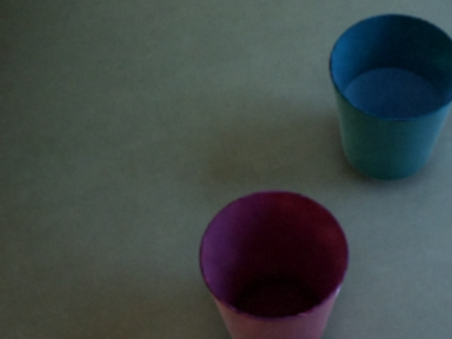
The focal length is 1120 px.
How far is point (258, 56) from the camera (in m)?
0.734
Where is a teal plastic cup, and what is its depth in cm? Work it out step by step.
Pixel: (377, 57)
Endpoints: (353, 166), (418, 18)
Apparent span = √((418 - 353)² + (166 - 18)²) = 162 px
Real span ≈ 9.7 cm
Distance = focal length × real span / apparent span = 1120 × 9.7 / 162 = 67.1 cm
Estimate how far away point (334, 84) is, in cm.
62.3
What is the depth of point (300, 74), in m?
0.727
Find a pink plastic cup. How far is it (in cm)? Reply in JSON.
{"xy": [271, 295], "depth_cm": 64.4}
